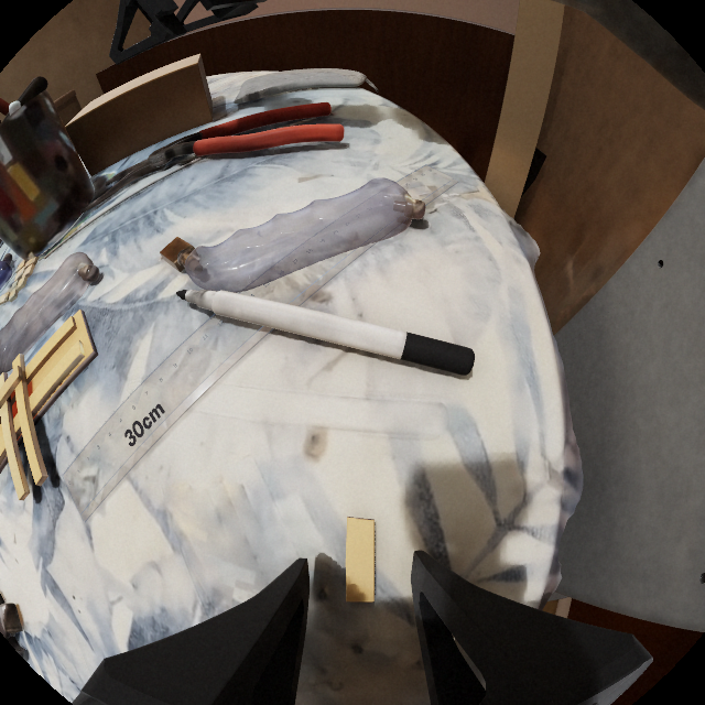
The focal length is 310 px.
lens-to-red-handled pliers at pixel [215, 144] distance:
20 centimetres.
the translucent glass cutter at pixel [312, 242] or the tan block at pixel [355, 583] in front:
The tan block.
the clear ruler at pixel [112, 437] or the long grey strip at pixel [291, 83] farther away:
The long grey strip.
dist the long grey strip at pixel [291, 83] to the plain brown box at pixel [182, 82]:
14 centimetres.
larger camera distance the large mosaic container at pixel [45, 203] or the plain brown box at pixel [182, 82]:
The plain brown box.
